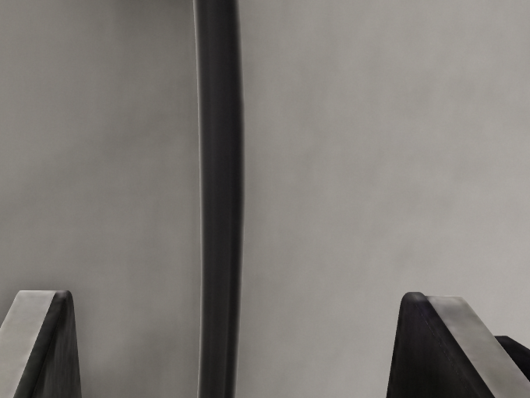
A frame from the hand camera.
The spot at pixel (209, 108) — how much sideways and how much up or down to line up? Tell me briefly.
0.3cm to the left and 3.1cm up, then it's aligned.
The spot at pixel (234, 103) — how much sideways and how much up or down to line up? Tell me briefly.
0.0cm to the right and 3.2cm up, then it's aligned.
The spot at pixel (242, 130) — how much sideways and how much up or down to line up? Tell me briefly.
0.2cm to the right and 2.8cm up, then it's aligned.
